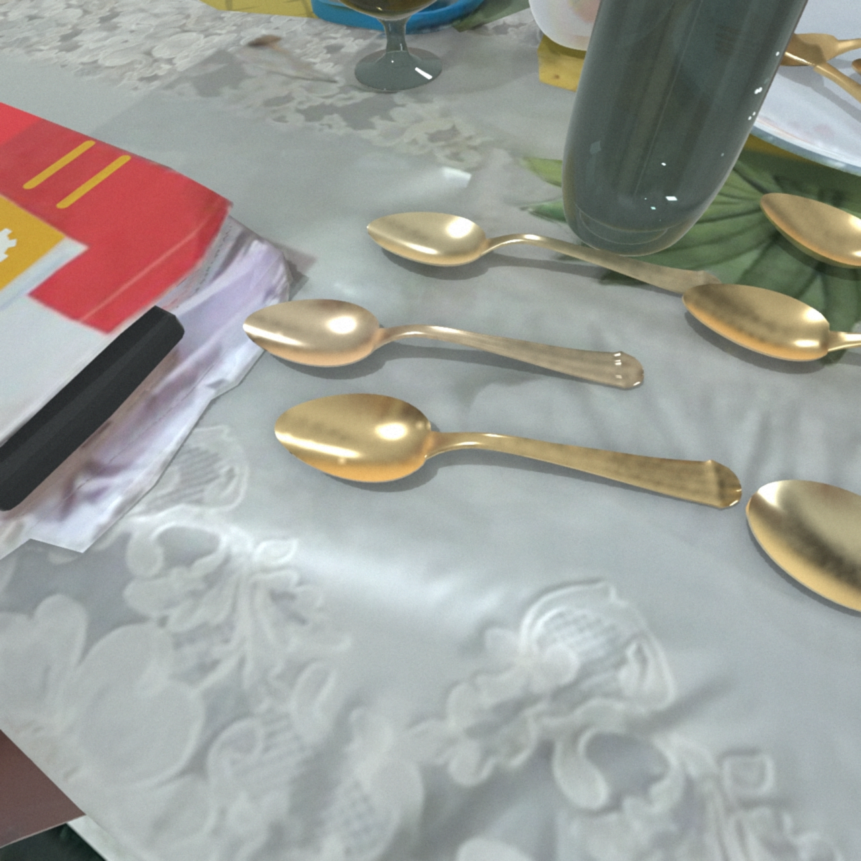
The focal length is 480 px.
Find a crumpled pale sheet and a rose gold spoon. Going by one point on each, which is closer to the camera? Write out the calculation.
Crumpled pale sheet: at (69, 523), depth ≈ 15.9 cm
Rose gold spoon: at (308, 341), depth ≈ 19.6 cm
Comparison: 15.9 < 19.6
Closer: crumpled pale sheet
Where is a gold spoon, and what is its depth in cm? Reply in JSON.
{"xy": [835, 243], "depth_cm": 21.3}
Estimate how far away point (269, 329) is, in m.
0.194
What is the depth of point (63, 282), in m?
0.177
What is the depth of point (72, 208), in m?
0.200
